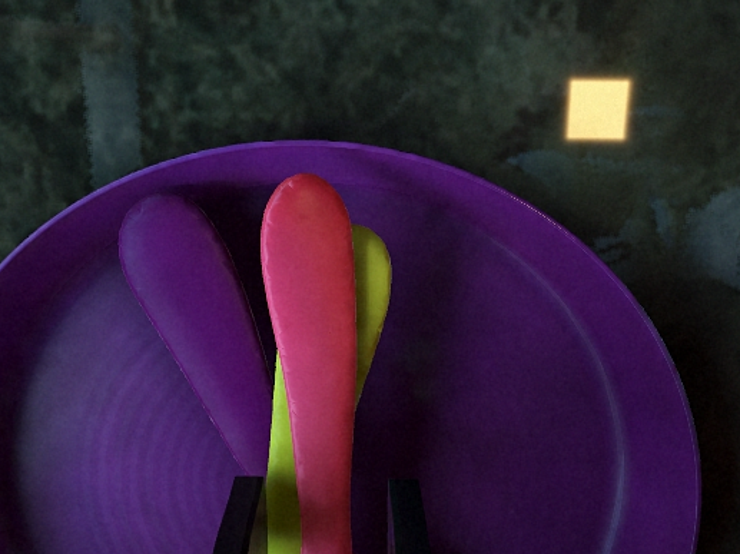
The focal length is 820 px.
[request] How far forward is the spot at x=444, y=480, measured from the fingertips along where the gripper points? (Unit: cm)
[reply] 2.5cm more.
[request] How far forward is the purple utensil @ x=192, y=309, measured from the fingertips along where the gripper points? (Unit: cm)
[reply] 0.9cm more.
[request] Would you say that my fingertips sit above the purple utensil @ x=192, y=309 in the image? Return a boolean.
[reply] False.
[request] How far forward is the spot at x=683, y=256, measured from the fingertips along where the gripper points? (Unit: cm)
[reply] 2.9cm more.
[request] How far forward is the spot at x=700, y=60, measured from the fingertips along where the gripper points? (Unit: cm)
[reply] 2.9cm more.
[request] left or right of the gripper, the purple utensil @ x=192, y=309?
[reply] Left, I think.
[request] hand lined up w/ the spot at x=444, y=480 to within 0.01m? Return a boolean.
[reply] False
